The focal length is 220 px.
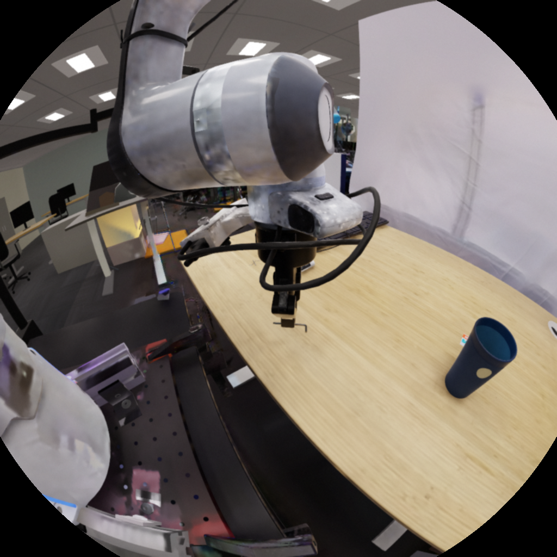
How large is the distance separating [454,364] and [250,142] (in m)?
0.389

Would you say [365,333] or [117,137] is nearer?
[117,137]

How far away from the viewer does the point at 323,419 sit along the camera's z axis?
25.6cm

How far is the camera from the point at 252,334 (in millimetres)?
396

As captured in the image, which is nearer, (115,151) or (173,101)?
(173,101)

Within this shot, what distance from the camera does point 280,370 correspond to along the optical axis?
32.9 centimetres

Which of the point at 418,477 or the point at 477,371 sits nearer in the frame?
the point at 418,477

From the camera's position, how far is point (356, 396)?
28.1cm

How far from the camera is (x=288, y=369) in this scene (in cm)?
33.1

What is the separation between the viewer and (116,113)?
10.6 centimetres

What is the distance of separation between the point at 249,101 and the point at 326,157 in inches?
2.53

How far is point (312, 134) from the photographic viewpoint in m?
0.102

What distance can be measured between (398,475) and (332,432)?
4.55 inches

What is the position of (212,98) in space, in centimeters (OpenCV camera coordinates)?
(-3.5, -9.6, 8.6)

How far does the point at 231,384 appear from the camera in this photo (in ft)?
3.296

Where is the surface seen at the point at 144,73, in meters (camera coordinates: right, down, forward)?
(-0.105, -0.161, 0.095)

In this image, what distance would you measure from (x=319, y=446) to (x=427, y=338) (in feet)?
0.944

